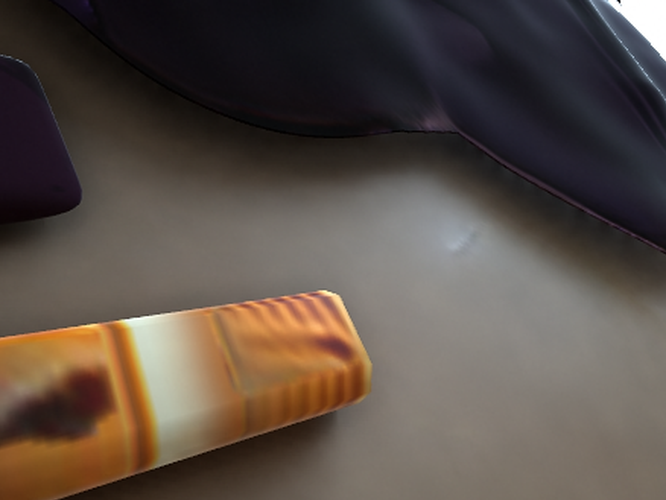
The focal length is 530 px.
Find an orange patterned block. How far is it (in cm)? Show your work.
Position in the image: (137, 395)
Edges: (107, 322), (154, 467)
Apparent size = √((154 - 107)² + (467 - 322)²) = 152 px
Physical size ≈ 3.6 cm
Distance from the camera = focal length × physical size / apparent size = 530 × 3.6 / 152 = 12.6 cm
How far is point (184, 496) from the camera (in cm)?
12.9
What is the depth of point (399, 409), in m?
0.175
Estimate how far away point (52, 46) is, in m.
0.195
